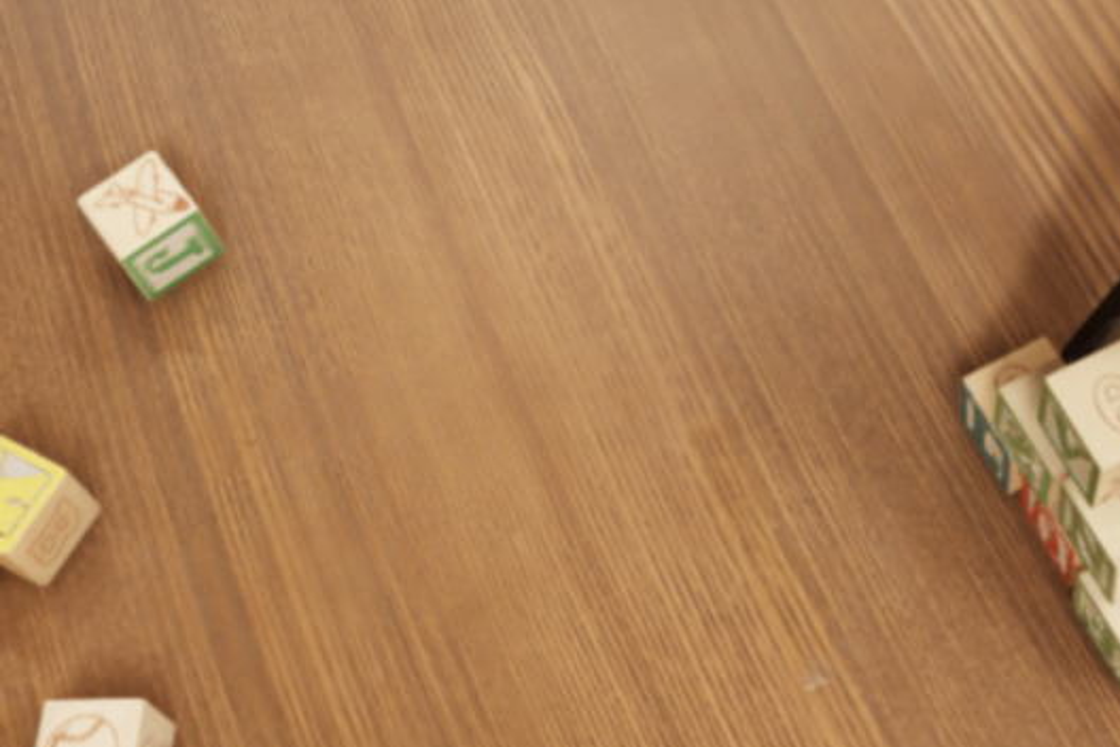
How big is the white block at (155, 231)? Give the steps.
True span ≈ 4.2 cm
Opposite edges: (115, 174), (188, 277)
Apparent span = sqrt((188 - 115)^2 + (277 - 174)^2) = 126 px
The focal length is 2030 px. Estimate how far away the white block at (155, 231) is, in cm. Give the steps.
Depth = focal length * true span / apparent span = 2030 * 4.2 / 126 = 67.7 cm
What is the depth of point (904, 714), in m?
0.588
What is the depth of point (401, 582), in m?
0.618
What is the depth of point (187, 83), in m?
0.719
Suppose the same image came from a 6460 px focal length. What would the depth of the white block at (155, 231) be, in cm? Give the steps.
Depth = focal length * true span / apparent span = 6460 * 4.2 / 126 = 215.3 cm
